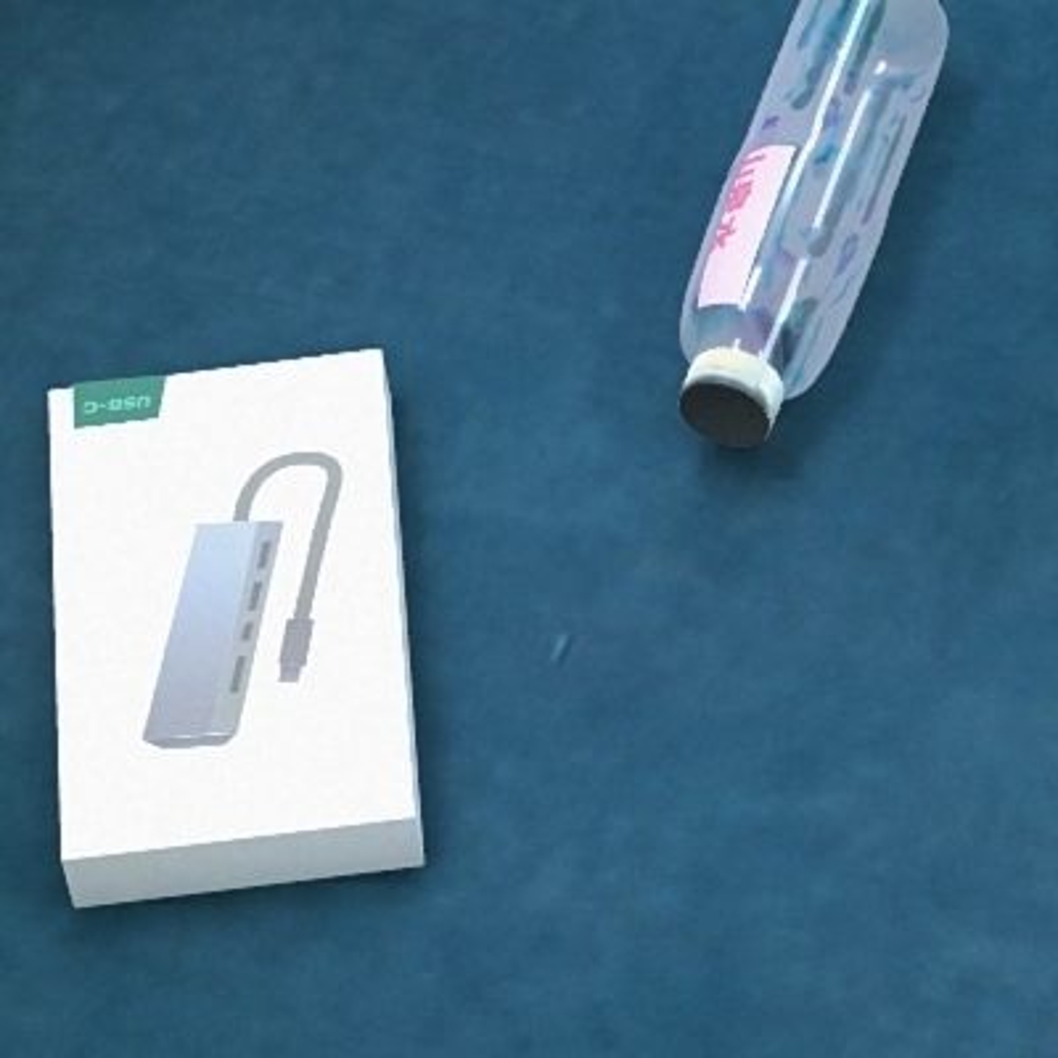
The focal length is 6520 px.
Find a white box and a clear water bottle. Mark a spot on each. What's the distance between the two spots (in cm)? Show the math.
White box: pixel (239, 577), depth ≈ 203.8 cm
Clear water bottle: pixel (821, 107), depth ≈ 211.2 cm
Difference in the image plane ≈ 23.7 cm
Depth difference = 211.2 - 203.8 = 7.4 cm
Distance = sqrt(difference in the image plane^2 + depth difference^2) = sqrt(23.7^2 + 7.4^2) = 24.8 cm
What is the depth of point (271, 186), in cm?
218.0
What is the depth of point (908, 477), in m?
2.079
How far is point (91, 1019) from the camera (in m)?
1.965
